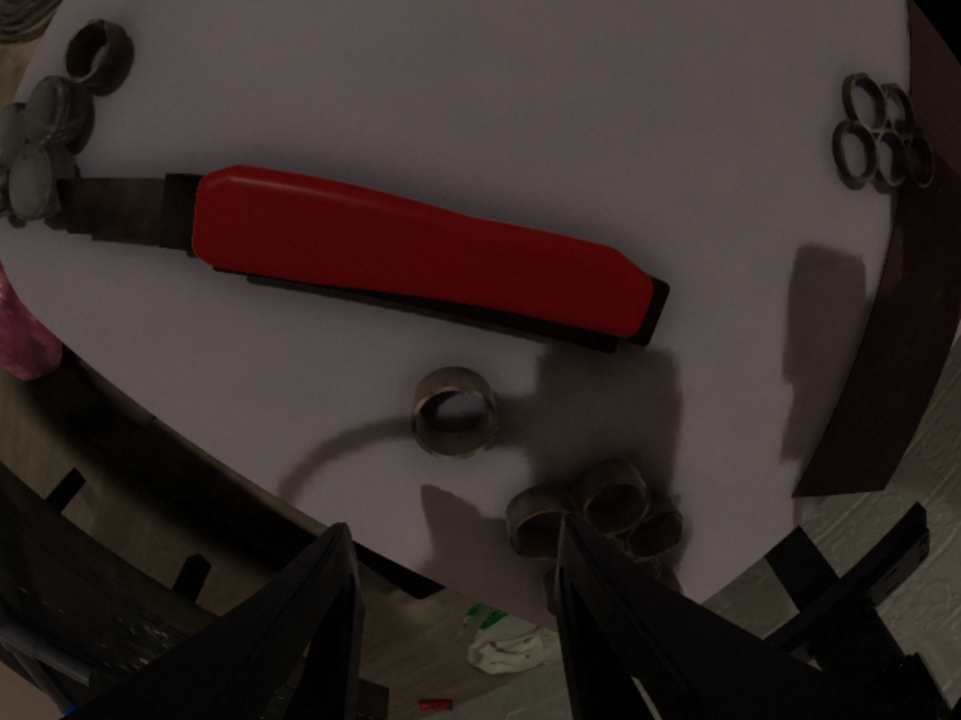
How much space is there between your fingertips and the single ring at 474,440? Answer: ~45 mm
In the end effector's frame, what displacement reaches the surface at 841,82? Answer: right 138 mm, then up 135 mm, then forward 53 mm
up or down in the picture so the gripper points at the surface at 189,36 Answer: up
Would lining up on the surface at 189,36 mean heading right? Answer: no
Should the arm shift up or down, in the image from its camera, to be aimed at the surface at 729,234? Answer: up
